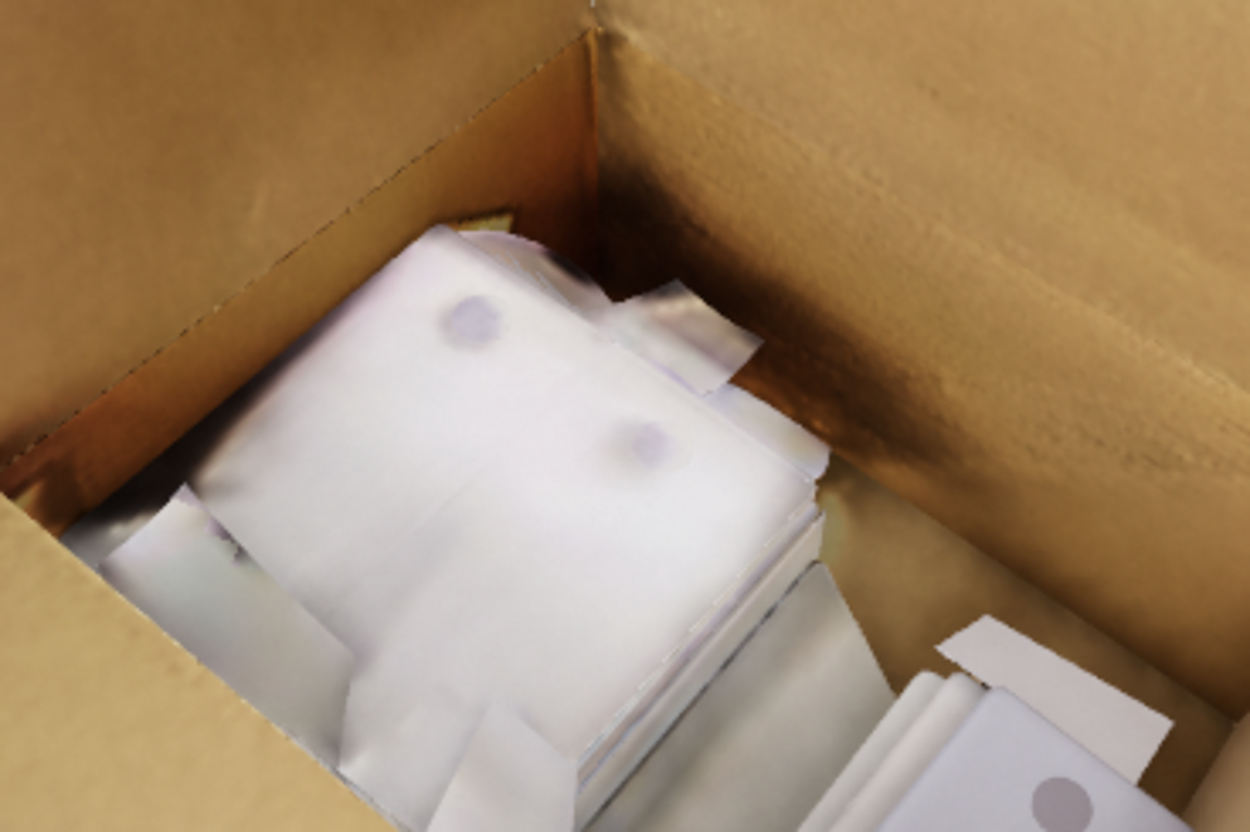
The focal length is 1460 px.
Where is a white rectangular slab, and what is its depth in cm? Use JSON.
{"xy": [599, 541], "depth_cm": 41.7}
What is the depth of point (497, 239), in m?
0.482
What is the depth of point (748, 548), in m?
0.420
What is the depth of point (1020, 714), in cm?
44.8
